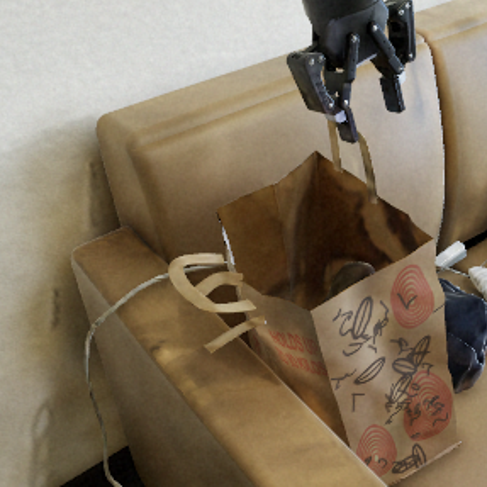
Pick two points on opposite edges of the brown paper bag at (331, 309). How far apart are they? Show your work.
Real size ~ 44.8 cm
Edge pixels: (251, 192), (434, 459)
Size in pixels = sqrt((434 - 251)**2 + (459 - 192)**2) = 324 px
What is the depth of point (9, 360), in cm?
104.7
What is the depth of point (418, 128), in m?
1.126
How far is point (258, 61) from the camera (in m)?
1.062
